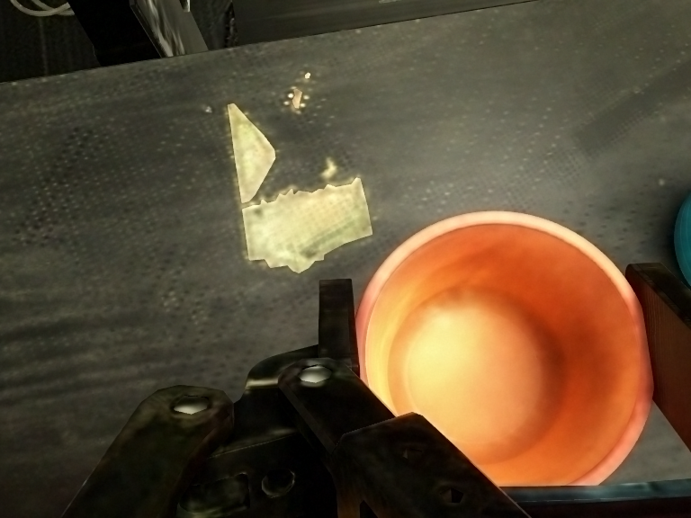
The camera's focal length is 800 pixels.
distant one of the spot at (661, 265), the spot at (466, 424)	the spot at (466, 424)
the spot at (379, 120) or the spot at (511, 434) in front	the spot at (511, 434)
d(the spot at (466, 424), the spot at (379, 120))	160 mm
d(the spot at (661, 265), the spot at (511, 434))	54 mm
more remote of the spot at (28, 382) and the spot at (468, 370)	the spot at (28, 382)
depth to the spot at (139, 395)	293 mm
